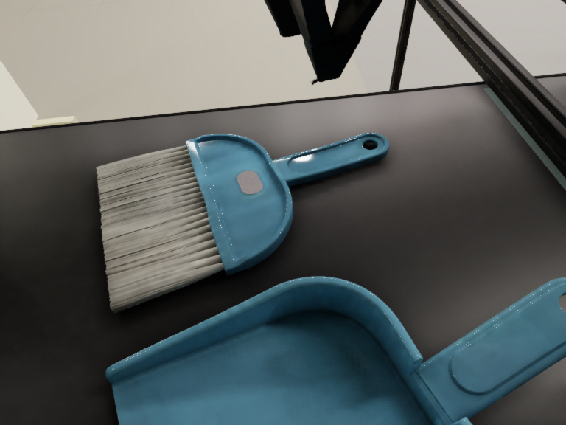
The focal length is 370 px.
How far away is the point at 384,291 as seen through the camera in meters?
0.200

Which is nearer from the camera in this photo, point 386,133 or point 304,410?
point 304,410

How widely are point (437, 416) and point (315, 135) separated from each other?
0.676 ft

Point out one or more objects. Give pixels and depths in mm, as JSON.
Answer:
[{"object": "blue hand brush", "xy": [175, 192], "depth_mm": 249}]

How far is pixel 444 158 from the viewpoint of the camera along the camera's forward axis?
0.264m

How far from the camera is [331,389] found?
0.551 feet

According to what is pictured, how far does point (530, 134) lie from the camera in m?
0.272

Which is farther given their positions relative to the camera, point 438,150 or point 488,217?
point 438,150

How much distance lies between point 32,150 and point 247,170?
187 mm

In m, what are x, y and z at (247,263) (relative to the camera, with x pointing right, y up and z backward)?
(-0.020, -0.029, -0.209)

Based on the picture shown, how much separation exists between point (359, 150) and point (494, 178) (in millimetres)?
93

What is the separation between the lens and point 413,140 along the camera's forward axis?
0.279m

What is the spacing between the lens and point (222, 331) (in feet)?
0.582

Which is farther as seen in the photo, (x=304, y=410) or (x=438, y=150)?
(x=438, y=150)

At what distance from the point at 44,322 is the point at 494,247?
0.259 m

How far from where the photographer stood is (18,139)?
1.028ft

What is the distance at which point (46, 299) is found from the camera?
211mm

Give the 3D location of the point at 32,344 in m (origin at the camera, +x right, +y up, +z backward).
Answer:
(-0.133, -0.070, -0.194)
